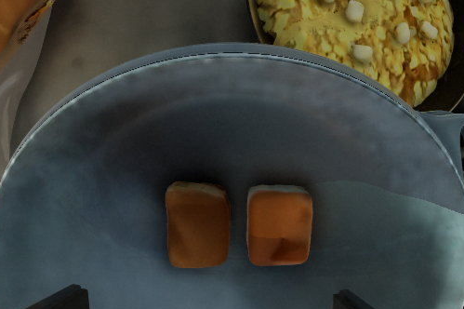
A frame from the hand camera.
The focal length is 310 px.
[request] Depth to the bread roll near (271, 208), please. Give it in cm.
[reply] 28.4 cm.
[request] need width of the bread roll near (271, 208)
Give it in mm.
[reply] 63 mm.
